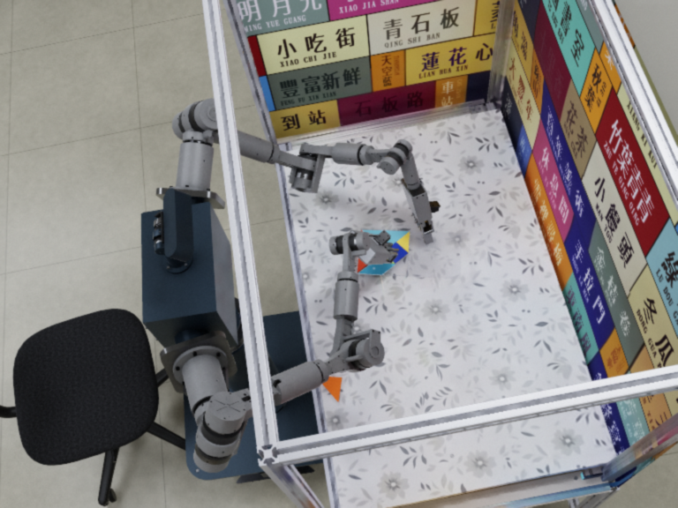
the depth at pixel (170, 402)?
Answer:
about 2.90 metres
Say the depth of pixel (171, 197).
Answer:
about 1.60 metres
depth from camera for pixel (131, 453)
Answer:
about 2.83 metres
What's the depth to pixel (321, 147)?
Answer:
about 2.14 metres
